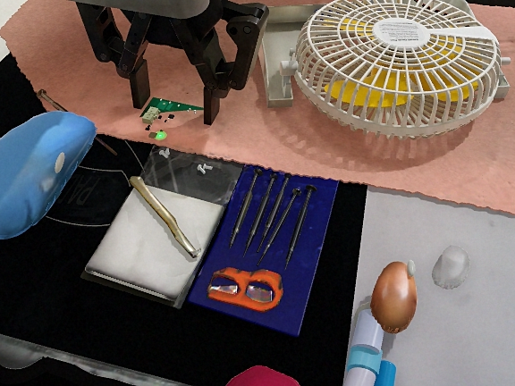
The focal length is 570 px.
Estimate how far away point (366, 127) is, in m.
0.425
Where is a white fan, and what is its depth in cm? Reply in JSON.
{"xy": [437, 56], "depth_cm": 46.4}
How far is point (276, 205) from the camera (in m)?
0.398
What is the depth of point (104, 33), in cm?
45.1
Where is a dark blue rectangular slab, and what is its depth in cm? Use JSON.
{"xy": [294, 286], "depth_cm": 35.3}
